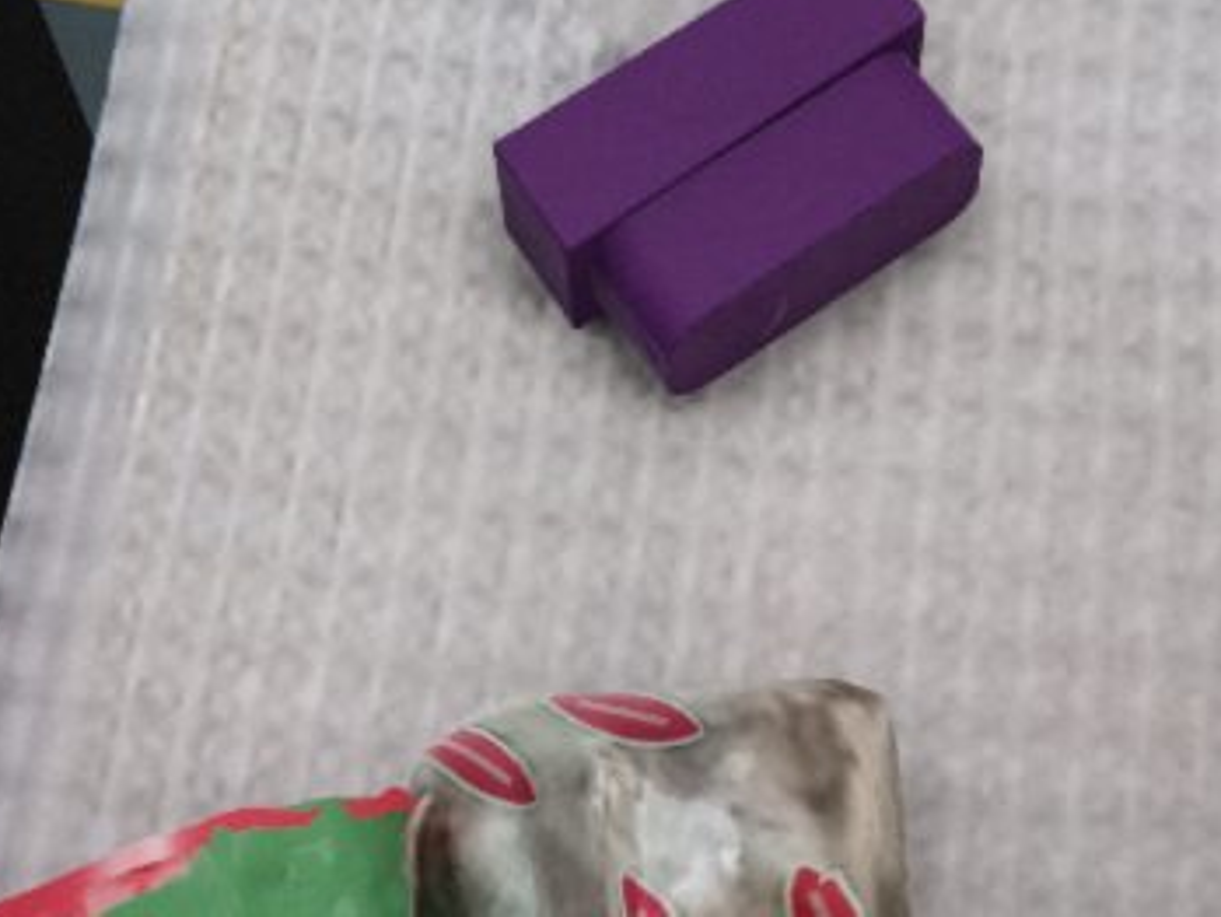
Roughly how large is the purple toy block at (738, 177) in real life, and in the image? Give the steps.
Actual size ≈ 6.1 cm
Endpoints: (549, 296), (919, 64)
Size in pixels = sqrt((919 - 549)^2 + (296 - 64)^2) = 437 px
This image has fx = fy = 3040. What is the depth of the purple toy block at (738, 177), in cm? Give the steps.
Distance = focal length * actual size / size in pixels = 3040 * 6.1 / 437 = 42.4 cm
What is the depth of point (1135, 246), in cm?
44.6
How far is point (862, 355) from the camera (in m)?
0.436
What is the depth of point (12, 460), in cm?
84.2
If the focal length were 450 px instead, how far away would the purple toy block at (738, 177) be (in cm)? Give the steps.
Distance = focal length * actual size / size in pixels = 450 * 6.1 / 437 = 6.3 cm
